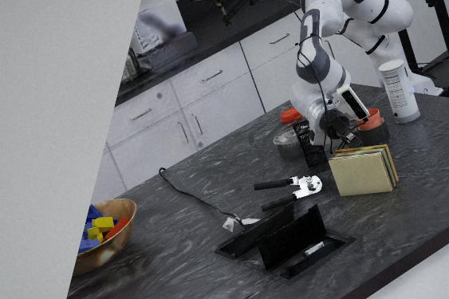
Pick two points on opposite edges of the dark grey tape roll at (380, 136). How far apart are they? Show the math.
True span: about 8.6 cm
Endpoints: (359, 136), (387, 127)
Span in pixels = sqrt((387 - 359)^2 + (136 - 127)^2) = 29 px
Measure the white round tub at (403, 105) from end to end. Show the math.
True span: about 17.1 cm
Endpoints: (392, 69), (409, 121)
Span in pixels = sqrt((409 - 392)^2 + (121 - 69)^2) = 55 px
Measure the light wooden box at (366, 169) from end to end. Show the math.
True span: about 16.9 cm
Endpoints: (332, 173), (394, 167)
Span in pixels = sqrt((394 - 332)^2 + (173 - 167)^2) = 62 px
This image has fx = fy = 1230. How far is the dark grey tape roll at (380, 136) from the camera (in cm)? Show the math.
Distance = focal length * true span / span in pixels = 1230 * 8.6 / 29 = 364.8 cm
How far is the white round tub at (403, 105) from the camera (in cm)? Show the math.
Distance = focal length * true span / span in pixels = 1230 * 17.1 / 55 = 382.4 cm
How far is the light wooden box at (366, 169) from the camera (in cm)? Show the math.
Distance = focal length * true span / span in pixels = 1230 * 16.9 / 62 = 335.3 cm
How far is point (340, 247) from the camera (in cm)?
306.6
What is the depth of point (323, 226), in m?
3.156
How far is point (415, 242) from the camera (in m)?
2.953
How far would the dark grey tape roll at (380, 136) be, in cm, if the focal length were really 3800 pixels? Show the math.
Distance = focal length * true span / span in pixels = 3800 * 8.6 / 29 = 1126.9 cm
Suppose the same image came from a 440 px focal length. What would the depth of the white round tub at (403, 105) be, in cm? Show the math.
Distance = focal length * true span / span in pixels = 440 * 17.1 / 55 = 136.8 cm
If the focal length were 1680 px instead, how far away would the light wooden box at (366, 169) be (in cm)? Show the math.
Distance = focal length * true span / span in pixels = 1680 * 16.9 / 62 = 457.9 cm
